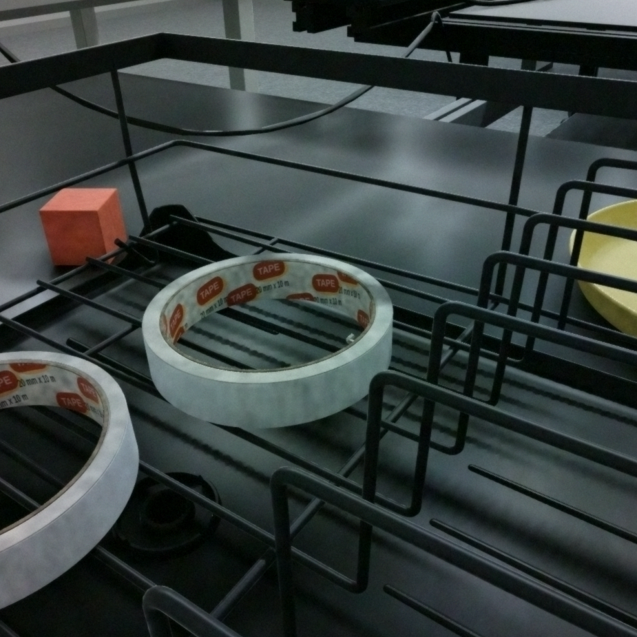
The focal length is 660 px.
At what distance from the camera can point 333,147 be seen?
58.2cm

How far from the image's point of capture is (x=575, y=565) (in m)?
0.200

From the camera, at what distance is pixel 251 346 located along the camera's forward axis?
30.3 centimetres

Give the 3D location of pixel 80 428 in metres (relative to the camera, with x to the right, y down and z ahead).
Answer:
(-0.079, 0.037, 0.219)

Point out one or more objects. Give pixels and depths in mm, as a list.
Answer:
- black dish rack [270,548]: 181 mm
- white tape roll [341,375]: 214 mm

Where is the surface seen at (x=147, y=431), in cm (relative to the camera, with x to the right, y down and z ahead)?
(-6.6, 4.4, 25.6)

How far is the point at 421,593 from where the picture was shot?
0.194 metres

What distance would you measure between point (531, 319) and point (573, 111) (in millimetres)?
75

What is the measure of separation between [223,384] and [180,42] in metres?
0.201

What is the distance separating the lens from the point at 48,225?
38.6 centimetres

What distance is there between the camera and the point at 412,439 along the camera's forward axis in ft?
0.691

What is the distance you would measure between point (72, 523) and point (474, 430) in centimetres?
14.7

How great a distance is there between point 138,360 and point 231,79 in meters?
1.442

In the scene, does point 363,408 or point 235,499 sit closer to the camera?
point 235,499

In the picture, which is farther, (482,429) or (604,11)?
(604,11)

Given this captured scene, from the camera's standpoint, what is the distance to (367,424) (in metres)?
0.131

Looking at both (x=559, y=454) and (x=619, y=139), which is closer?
(x=559, y=454)

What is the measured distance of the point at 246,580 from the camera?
0.173 meters
